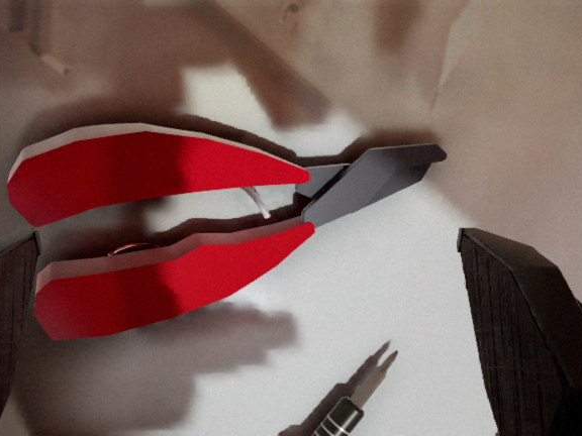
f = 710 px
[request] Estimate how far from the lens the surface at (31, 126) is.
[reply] 19.9 centimetres
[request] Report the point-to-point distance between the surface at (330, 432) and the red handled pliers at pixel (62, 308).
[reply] 9.3 centimetres
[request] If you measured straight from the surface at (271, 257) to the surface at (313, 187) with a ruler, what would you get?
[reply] 2.5 centimetres
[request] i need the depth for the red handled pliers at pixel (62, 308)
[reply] 19.3 centimetres
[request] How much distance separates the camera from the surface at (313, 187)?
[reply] 21.2 centimetres
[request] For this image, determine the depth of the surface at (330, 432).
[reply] 22.6 centimetres
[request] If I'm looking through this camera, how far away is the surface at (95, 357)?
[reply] 21.7 centimetres
